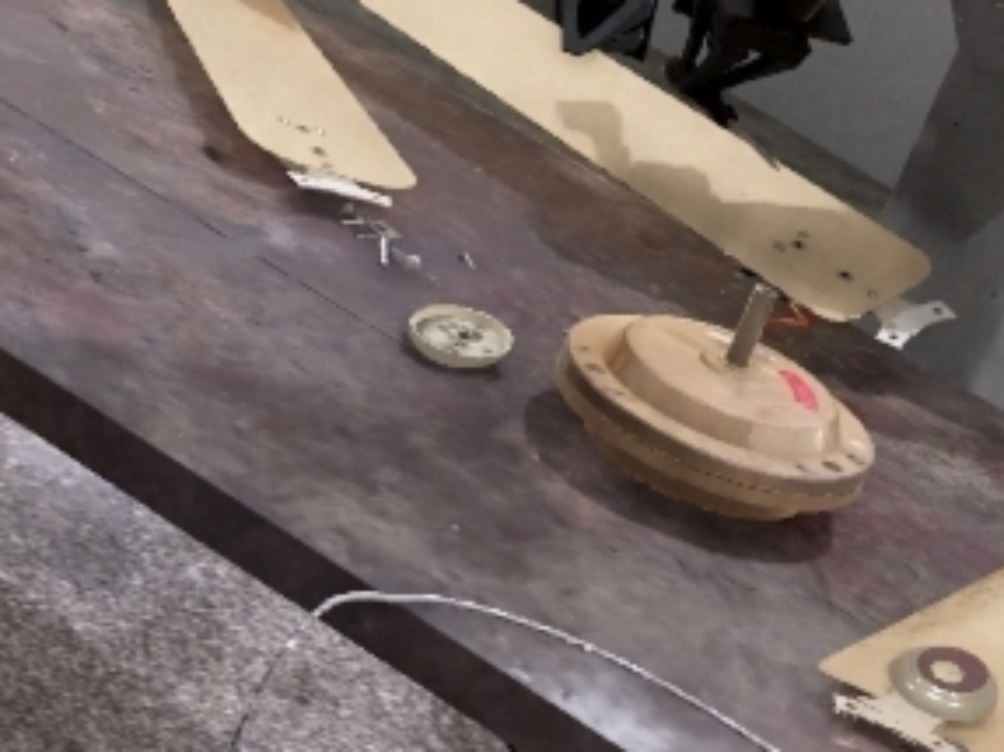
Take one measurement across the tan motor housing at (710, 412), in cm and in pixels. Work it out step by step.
Actual size ≈ 15.1 cm
Endpoints: (587, 434), (829, 392)
Size in the image = √((829 − 587)² + (434 − 392)²) = 246 px
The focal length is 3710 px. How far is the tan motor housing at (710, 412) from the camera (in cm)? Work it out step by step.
Depth = focal length × actual size ÷ size in the image = 3710 × 15.1 ÷ 246 = 227.7 cm
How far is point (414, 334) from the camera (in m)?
2.240
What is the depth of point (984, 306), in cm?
291.0
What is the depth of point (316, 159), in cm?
242.4
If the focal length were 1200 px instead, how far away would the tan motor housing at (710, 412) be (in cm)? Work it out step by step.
Depth = focal length × actual size ÷ size in the image = 1200 × 15.1 ÷ 246 = 73.7 cm
